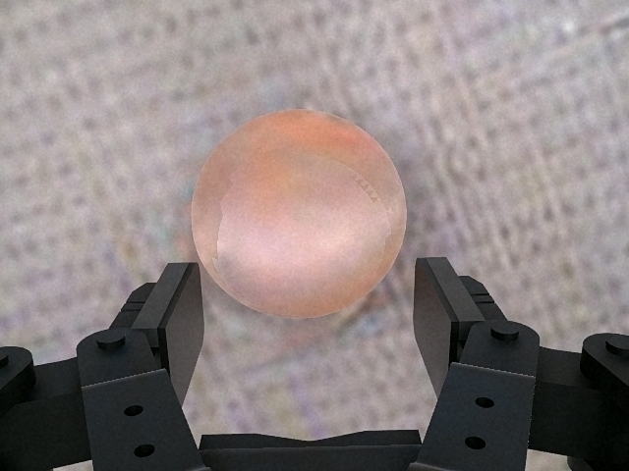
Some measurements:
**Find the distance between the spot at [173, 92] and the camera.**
Approximately 22.0 centimeters.

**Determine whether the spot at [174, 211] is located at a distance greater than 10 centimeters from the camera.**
Yes.

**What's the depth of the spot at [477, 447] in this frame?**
7.9 centimeters, roughly.

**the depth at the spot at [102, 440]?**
I'd say 7.9 centimeters.

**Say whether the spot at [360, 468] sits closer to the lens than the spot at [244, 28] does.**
Yes.

